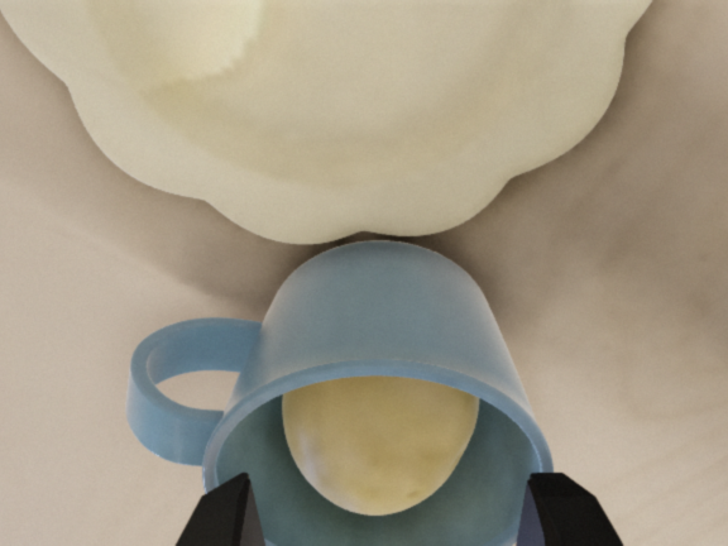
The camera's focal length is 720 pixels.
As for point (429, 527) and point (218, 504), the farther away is point (429, 527).
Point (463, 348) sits 11 centimetres from the camera.
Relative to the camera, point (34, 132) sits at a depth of 13 centimetres.
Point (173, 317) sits 15 centimetres from the camera.
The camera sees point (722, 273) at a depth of 14 centimetres.
